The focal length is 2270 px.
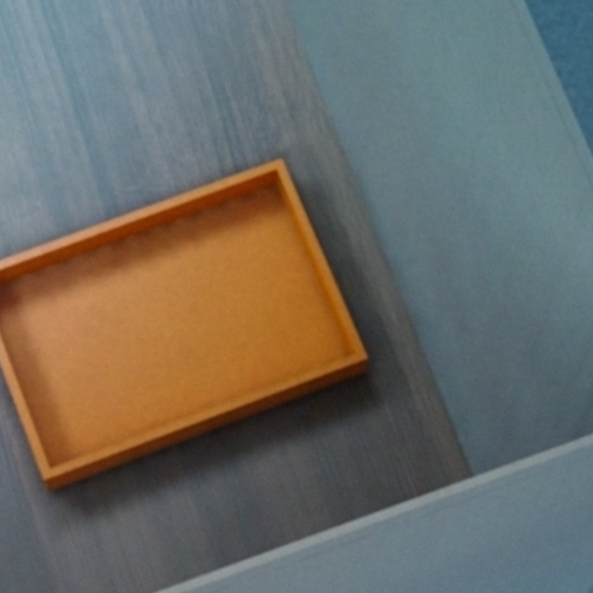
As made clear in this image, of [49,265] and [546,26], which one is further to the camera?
[546,26]

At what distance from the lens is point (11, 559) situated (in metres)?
2.009

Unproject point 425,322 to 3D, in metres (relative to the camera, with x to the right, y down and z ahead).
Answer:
(0.115, 0.023, 2.026)

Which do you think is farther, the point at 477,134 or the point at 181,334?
the point at 181,334

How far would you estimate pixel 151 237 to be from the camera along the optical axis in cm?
211.0

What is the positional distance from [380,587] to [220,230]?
2.435 feet

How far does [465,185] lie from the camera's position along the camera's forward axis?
1.686 meters

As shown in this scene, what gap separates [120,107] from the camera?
7.088 ft

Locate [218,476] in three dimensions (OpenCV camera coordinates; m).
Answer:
(-0.070, 0.161, 2.037)

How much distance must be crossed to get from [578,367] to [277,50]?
29.20 inches

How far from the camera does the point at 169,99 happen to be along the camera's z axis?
7.099ft

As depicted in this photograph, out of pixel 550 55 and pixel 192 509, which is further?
pixel 550 55

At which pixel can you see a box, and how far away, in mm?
[107, 336], 2076 mm

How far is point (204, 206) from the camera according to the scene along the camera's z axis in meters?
2.113

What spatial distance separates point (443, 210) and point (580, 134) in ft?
1.502

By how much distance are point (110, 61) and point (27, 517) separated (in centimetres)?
45.3

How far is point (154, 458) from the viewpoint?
6.699 feet

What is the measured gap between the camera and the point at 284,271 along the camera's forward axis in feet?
6.889
